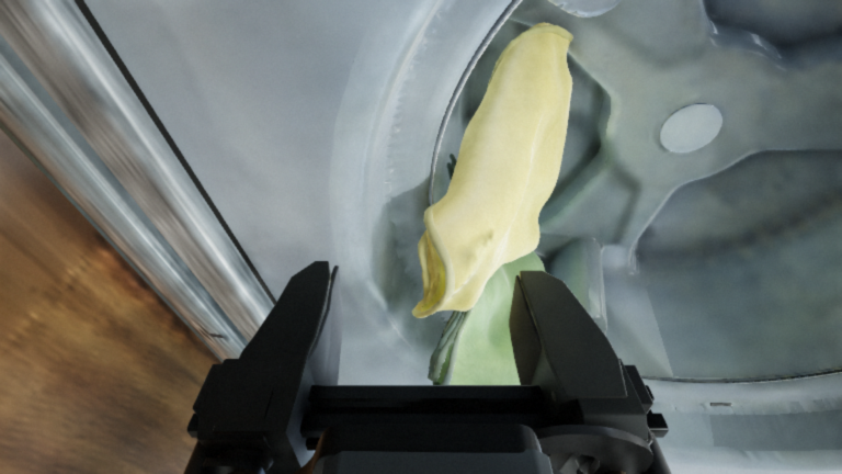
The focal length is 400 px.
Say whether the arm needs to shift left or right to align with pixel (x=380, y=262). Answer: Pretty sure it's left.
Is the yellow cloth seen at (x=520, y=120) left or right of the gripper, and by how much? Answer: About 3.4 centimeters right, I think.
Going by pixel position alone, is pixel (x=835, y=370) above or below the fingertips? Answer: In the camera image, pixel (x=835, y=370) is below the fingertips.
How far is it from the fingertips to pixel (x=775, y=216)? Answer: 23.9 centimeters, roughly.
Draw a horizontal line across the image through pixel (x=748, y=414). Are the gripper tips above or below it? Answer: The gripper tips appear above pixel (x=748, y=414) in the image.
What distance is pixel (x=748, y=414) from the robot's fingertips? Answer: approx 20.4 centimeters
